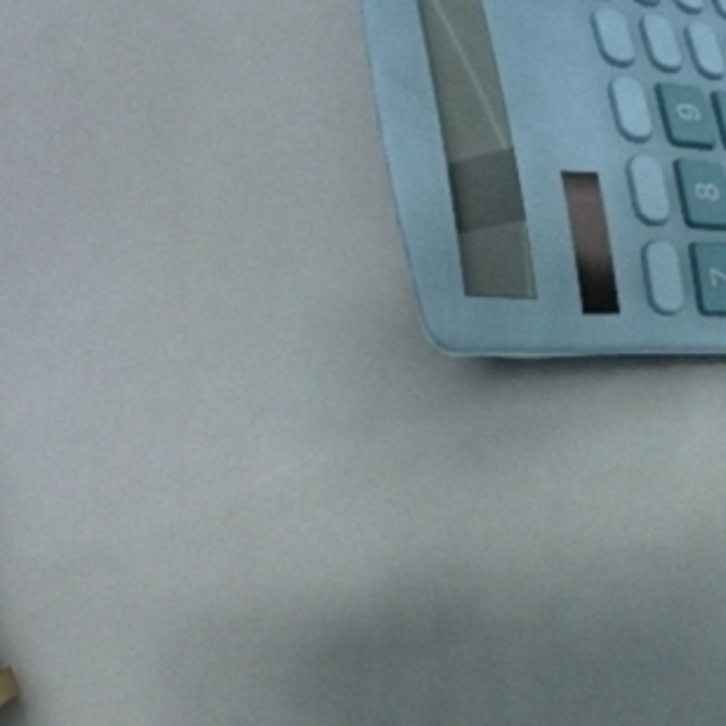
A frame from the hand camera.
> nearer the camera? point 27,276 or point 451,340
Point 451,340
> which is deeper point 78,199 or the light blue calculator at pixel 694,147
Point 78,199
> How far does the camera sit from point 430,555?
169 millimetres
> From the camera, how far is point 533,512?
168 millimetres
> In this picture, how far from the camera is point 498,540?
168 millimetres
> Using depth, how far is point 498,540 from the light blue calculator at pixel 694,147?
115 millimetres
